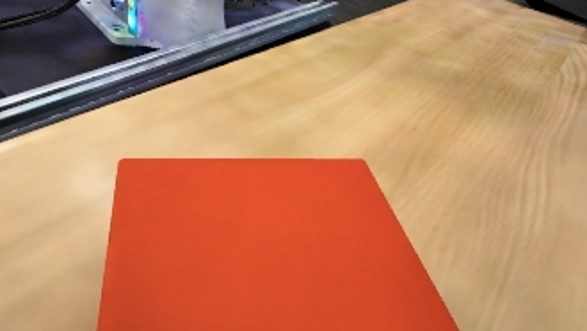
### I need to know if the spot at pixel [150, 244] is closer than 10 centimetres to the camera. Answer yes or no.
Yes.

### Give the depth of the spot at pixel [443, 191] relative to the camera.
20.0 centimetres from the camera.

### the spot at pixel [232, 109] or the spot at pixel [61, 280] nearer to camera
It's the spot at pixel [61, 280].

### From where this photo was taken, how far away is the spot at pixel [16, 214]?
The camera is 12.5 centimetres from the spot at pixel [16, 214].

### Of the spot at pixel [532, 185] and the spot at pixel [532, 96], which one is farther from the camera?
The spot at pixel [532, 96] is the farther one.

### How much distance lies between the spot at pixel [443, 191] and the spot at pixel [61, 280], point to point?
approx 16.7 centimetres

